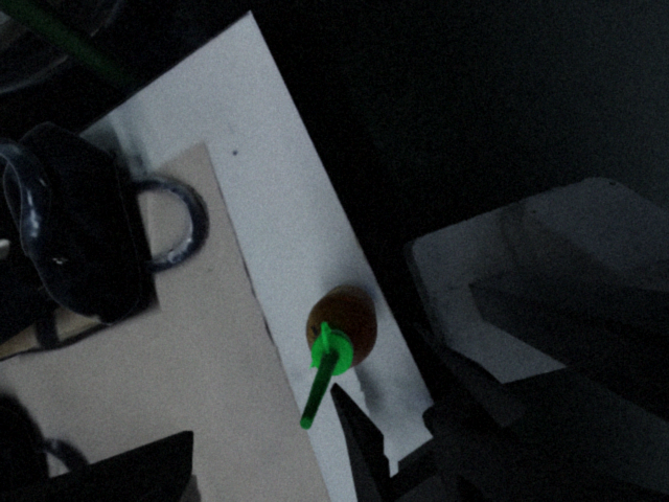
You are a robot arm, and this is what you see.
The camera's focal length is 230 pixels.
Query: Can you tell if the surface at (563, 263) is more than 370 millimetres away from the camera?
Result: yes
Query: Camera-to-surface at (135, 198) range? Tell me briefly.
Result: It's roughly 306 millimetres from the lens.
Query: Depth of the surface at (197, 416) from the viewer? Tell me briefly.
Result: 287 millimetres or so.
